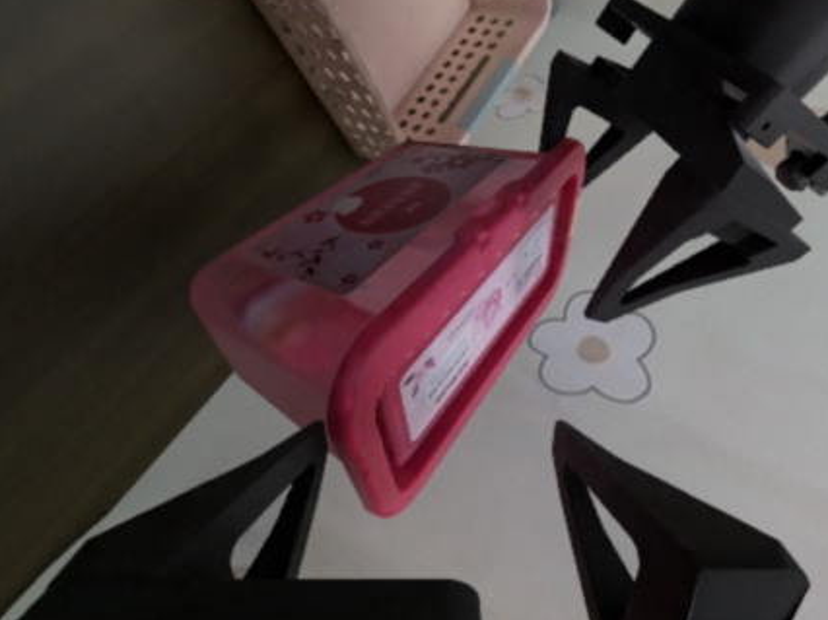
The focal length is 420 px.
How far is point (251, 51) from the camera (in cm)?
27.1
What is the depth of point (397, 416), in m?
0.15
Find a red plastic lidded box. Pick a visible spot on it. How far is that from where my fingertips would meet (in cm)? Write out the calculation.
Where the fingertips would meet: pixel (439, 436), depth ≈ 14.9 cm
Red plastic lidded box: pixel (387, 331), depth ≈ 11.4 cm
Ahead = object depth - fingertip depth = 11.4 - 14.9 = -3.5 cm
Right of the fingertips ≈ -1.4 cm
Down from the fingertips ≈ -3.7 cm
Total distance = sqrt(ahead^2 + right^2 + down^2) = sqrt((-3.5)^2 + (-1.4)^2 + (-3.7)^2) = 5.3 cm
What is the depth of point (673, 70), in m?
0.14
